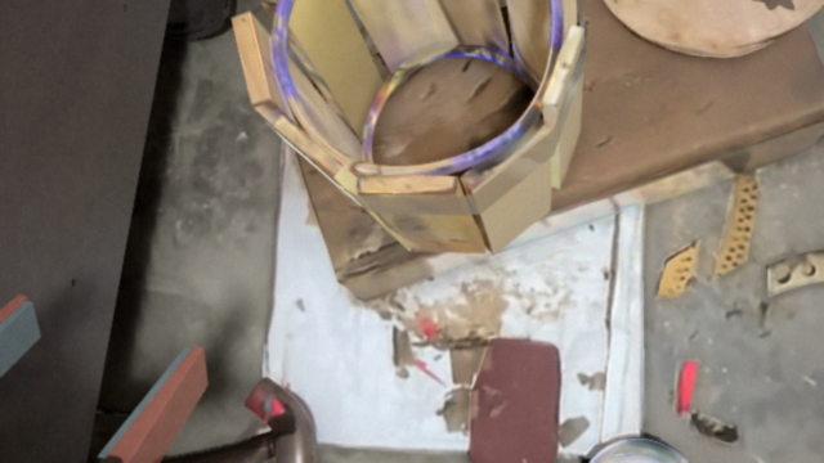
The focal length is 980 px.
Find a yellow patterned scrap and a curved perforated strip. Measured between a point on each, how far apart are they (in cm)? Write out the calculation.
Yellow patterned scrap: at (740, 241), depth ≈ 76.3 cm
Curved perforated strip: at (793, 272), depth ≈ 75.0 cm
Offset across the image ≈ 4.3 cm
Depth offset = 76.3 - 75.0 = 1.3 cm
Total distance = √(offset across the image² + depth offset²) = √(4.3² + 1.3²) = 4.5 cm
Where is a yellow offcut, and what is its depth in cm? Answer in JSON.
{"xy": [680, 260], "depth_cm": 76.7}
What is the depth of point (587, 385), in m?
0.758
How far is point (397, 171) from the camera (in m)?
0.512
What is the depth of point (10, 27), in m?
0.491
